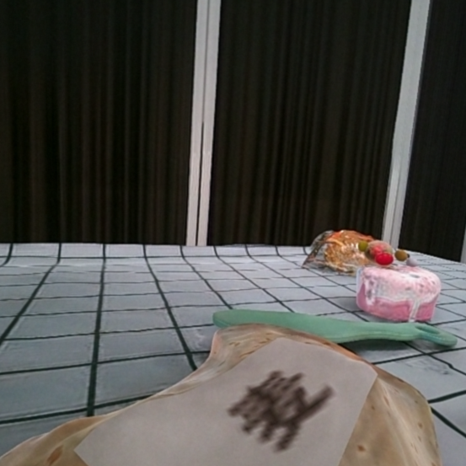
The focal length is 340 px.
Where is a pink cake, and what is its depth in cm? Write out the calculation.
Pixel: (375, 292)
Opposite edges: (386, 318), (403, 250)
Size in the image = sqrt((403 - 386)**2 + (318 - 250)**2) = 70 px
Physical size ~ 5.9 cm
Depth = focal length * physical size / size in the image = 340 * 5.9 / 70 = 28.7 cm
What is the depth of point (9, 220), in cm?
64.1
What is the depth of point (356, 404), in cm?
7.5
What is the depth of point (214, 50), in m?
0.75
